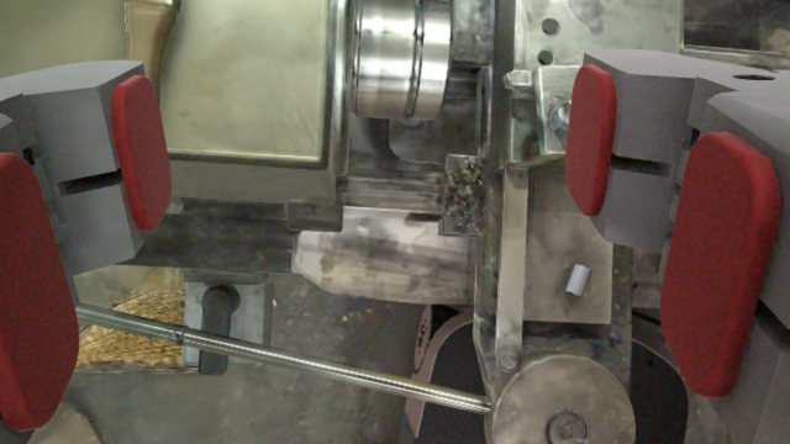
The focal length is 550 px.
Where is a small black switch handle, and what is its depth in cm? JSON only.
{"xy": [220, 306], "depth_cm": 54.1}
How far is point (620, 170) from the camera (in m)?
0.109
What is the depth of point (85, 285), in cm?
117.8
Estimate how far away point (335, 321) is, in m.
1.219
